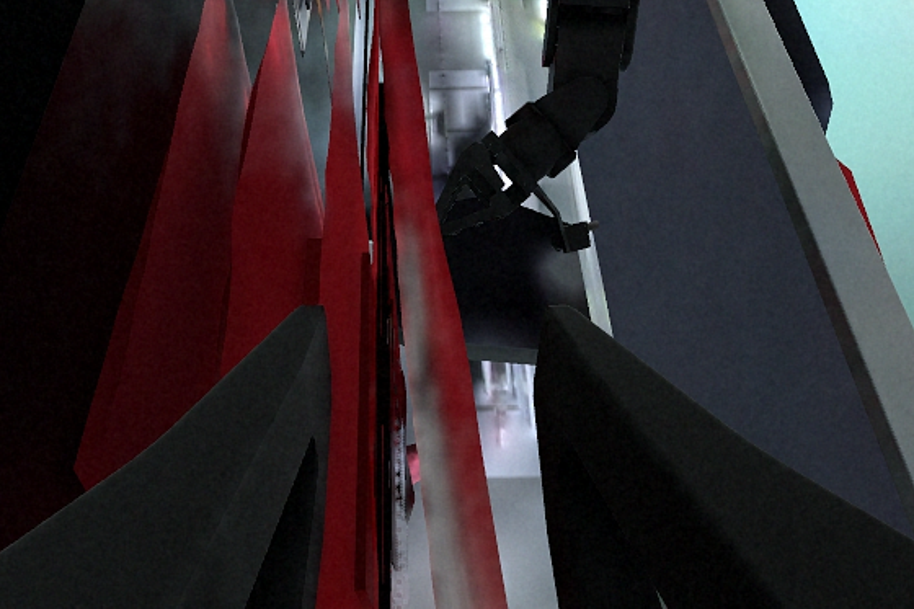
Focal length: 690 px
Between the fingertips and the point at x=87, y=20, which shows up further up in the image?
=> the point at x=87, y=20
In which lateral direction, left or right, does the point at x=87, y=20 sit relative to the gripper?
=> left
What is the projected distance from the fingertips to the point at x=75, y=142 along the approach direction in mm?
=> 91 mm
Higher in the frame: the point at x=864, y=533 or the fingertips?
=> the fingertips
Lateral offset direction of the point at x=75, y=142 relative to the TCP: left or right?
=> left
